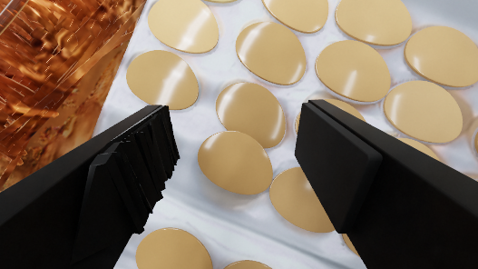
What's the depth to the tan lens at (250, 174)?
around 4.3 in
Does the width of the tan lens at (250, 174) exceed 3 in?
no
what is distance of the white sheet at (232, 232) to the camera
around 4.6 in
